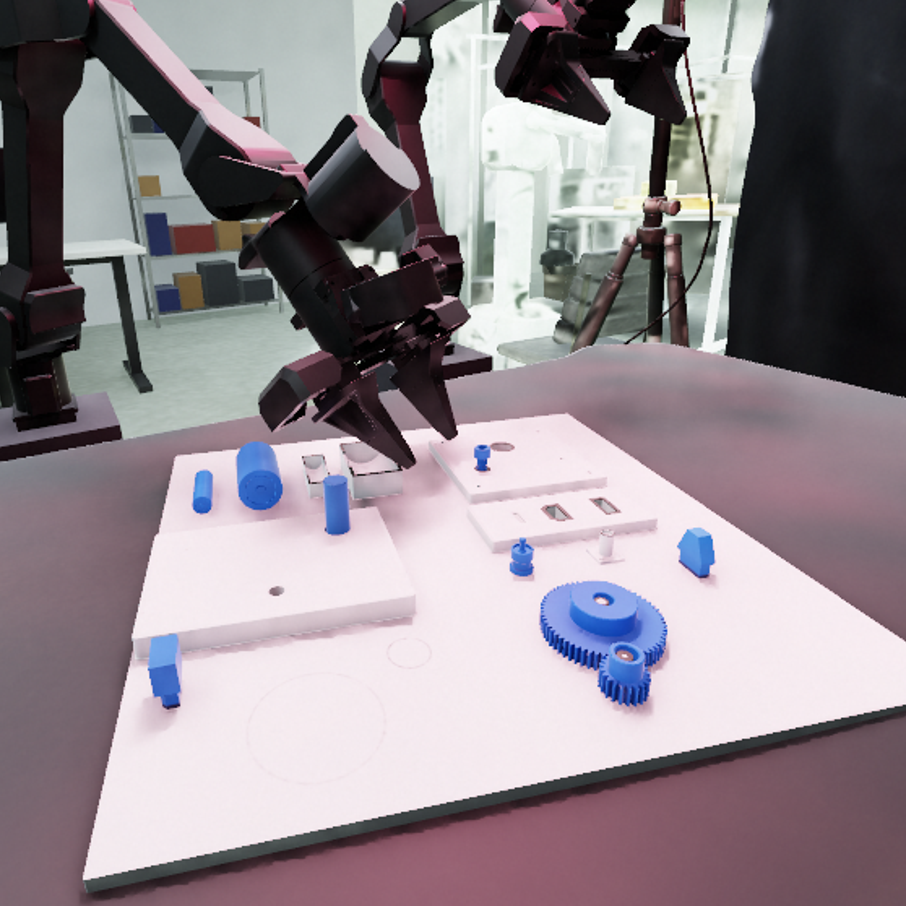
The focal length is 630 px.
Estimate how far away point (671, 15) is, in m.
0.849
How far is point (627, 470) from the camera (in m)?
0.514
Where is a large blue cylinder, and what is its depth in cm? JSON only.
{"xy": [262, 471], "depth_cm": 46.3}
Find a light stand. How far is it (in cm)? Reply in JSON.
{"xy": [609, 286], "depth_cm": 101.2}
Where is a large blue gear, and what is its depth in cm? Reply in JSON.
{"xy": [586, 642], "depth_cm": 31.2}
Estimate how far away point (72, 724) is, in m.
0.297
